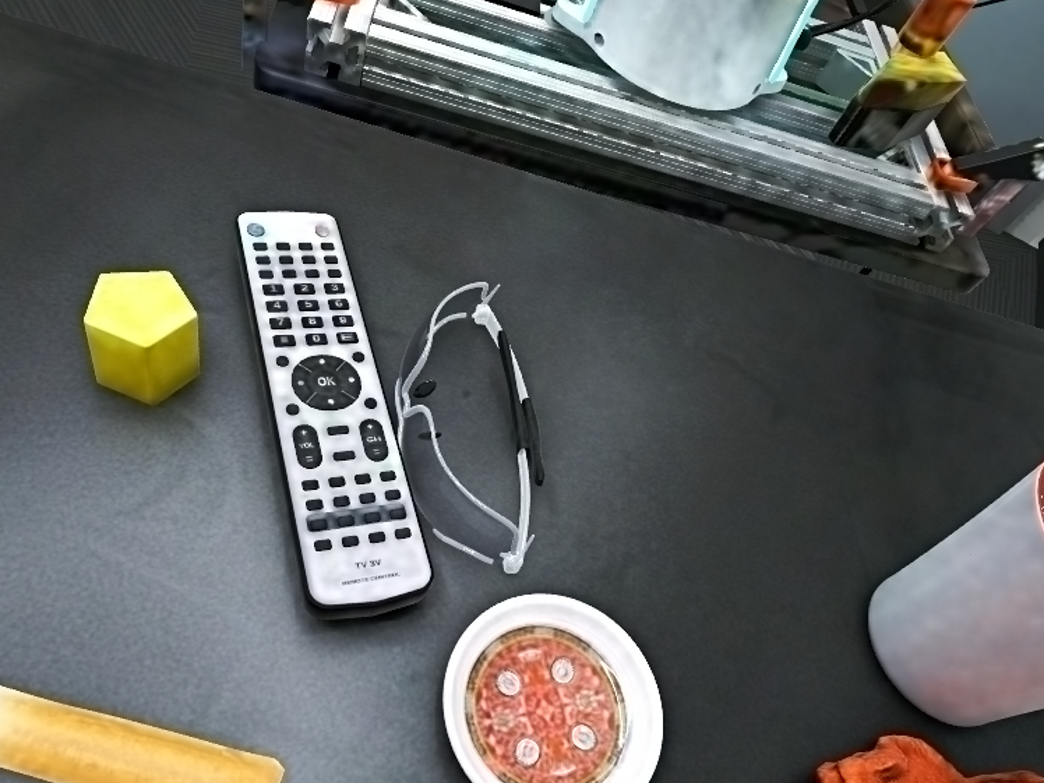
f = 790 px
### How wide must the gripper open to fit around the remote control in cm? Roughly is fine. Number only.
5

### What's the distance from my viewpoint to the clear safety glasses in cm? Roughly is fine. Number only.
31

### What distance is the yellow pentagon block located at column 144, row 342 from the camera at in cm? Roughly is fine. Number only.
30

